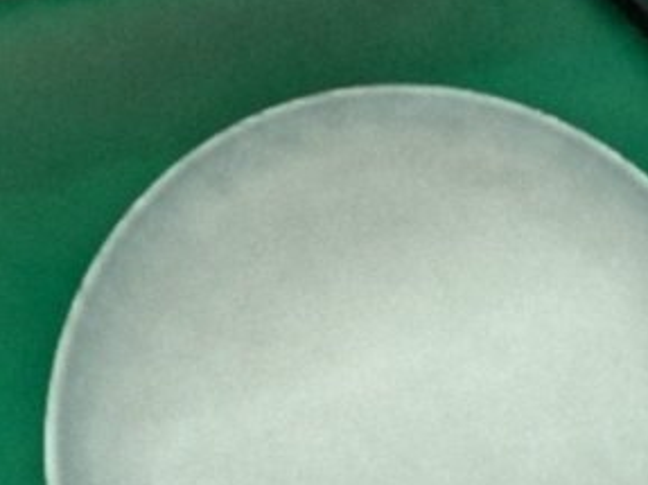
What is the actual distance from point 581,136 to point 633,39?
111mm

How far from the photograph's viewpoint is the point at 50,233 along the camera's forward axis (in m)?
0.207

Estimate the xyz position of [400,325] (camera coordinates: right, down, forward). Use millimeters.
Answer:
(27, 29, 170)

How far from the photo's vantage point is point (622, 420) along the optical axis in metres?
0.148

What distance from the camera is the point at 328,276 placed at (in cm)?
18.2

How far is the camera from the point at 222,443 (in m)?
0.157

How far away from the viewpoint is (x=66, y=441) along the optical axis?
0.458 feet

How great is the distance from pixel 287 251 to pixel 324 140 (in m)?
0.046

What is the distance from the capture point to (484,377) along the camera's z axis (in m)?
0.159

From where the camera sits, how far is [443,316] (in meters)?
0.170

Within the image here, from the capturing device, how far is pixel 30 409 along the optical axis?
0.569 feet

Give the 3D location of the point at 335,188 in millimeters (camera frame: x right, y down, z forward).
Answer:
(6, -21, 197)

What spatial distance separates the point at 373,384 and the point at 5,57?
0.239m

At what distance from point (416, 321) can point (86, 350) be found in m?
0.103

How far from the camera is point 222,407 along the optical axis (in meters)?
0.162

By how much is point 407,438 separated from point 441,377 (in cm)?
2.2

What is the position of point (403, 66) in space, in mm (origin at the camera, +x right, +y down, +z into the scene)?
(39, -83, 239)
